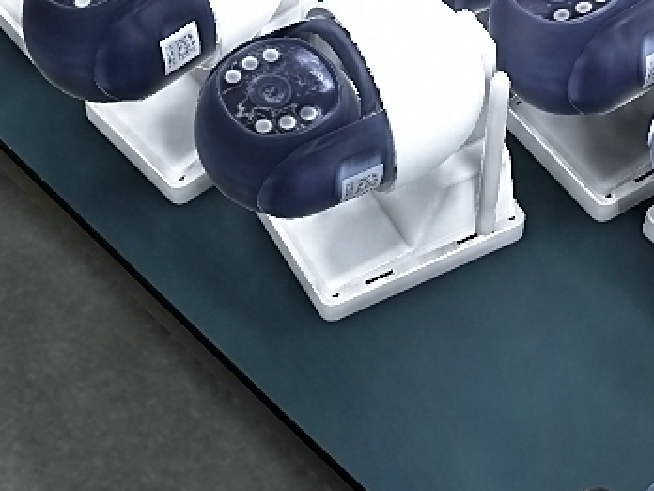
What distance is there between the spot at 256,200 and the spot at 262,175? Answer in m. Just the number.
Answer: 0.021
Depth to the spot at 256,200, please. Answer in m. Just the number.
Answer: 0.924
Where along the depth axis is the spot at 57,273, counting from the camera? Answer in m. Just the number.
Answer: 2.020
Distance from the spot at 10,153 to the spot at 6,187? Answer in m. Just the number.
Answer: 1.008
dist the spot at 513,44 to the spot at 57,273? Answer in m. Just the number.
Answer: 1.157
Judge whether the spot at 10,153 lies more than 0.5 m away from the camera.
Answer: Yes.
The spot at 284,288 is how far from the camera? Answer in m. Just the number.
Answer: 1.044
Checking: how far is the spot at 262,175 from my camera right now? Answer in m. Just the number.
Answer: 0.909
